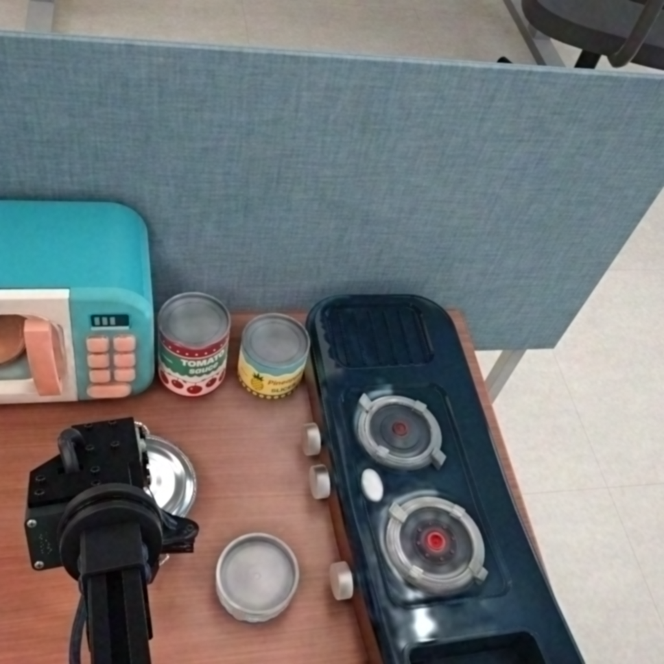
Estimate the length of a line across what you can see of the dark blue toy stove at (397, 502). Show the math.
Actual size ≈ 16.5 cm
Endpoints: (333, 527), (501, 462)
Size in the image = √((501 − 333)² + (527 − 462)²) = 180 px
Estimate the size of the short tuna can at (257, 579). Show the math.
Actual size ≈ 7.0 cm
Endpoints: (257, 533), (257, 624)
Size in the image = 624 − 533 = 91 px
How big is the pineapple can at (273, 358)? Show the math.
Actual size ≈ 8.4 cm
Endpoints: (268, 399), (279, 313)
Size in the image = √((279 − 268)² + (399 − 313)²) = 87 px
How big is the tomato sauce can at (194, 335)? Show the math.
Actual size ≈ 10.1 cm
Endpoints: (194, 292), (194, 397)
Size in the image = 397 − 292 = 105 px
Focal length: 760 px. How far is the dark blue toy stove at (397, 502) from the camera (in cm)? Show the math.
Distance = focal length × actual size ÷ size in the image = 760 × 16.5 ÷ 180 = 69.7 cm
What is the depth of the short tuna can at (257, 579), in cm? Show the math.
Distance = focal length × actual size ÷ size in the image = 760 × 7.0 ÷ 91 = 58.5 cm
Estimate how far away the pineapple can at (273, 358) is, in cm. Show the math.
Distance = focal length × actual size ÷ size in the image = 760 × 8.4 ÷ 87 = 73.4 cm
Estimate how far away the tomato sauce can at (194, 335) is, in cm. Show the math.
Distance = focal length × actual size ÷ size in the image = 760 × 10.1 ÷ 105 = 73.1 cm
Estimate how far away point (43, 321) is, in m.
0.600
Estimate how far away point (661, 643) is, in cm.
137.3
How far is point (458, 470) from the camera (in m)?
0.682
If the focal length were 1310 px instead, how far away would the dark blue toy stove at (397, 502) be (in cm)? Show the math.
Distance = focal length × actual size ÷ size in the image = 1310 × 16.5 ÷ 180 = 120.1 cm
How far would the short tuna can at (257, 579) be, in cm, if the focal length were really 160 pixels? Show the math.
Distance = focal length × actual size ÷ size in the image = 160 × 7.0 ÷ 91 = 12.3 cm
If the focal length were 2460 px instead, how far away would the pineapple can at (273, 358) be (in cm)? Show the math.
Distance = focal length × actual size ÷ size in the image = 2460 × 8.4 ÷ 87 = 237.5 cm
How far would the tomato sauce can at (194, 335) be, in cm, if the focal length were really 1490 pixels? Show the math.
Distance = focal length × actual size ÷ size in the image = 1490 × 10.1 ÷ 105 = 143.3 cm
